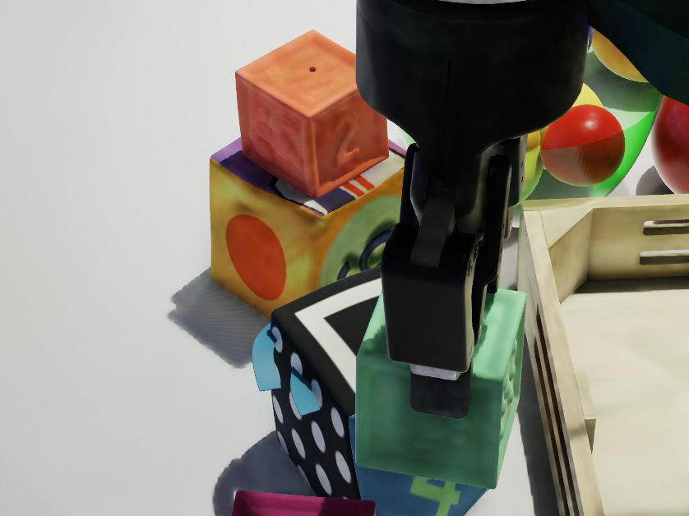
From this vantage point, how far off is the point at (x=187, y=326)?
Options: 0.932 meters | 1.911 meters | 0.455 meters
0.932 meters
How far does the orange block at (x=335, y=135) lie from the point of view of this shot?
Options: 1.735 meters | 3.435 meters | 0.876 meters
0.876 meters
Estimate depth: the point at (x=327, y=421).
Options: 1.535 meters | 0.410 meters | 0.793 meters
0.793 meters
What is the distance between the camera and the point at (x=615, y=240)?
Options: 0.931 meters | 1.405 meters | 0.617 meters
0.931 meters
What is the distance between the camera and the point at (x=186, y=262)?
Options: 0.600 meters | 1.572 meters | 2.545 meters | 0.971 meters
0.971 meters
quick q: the point at (x=144, y=95) under 2 meters from the cam?
Options: Yes | No
Yes
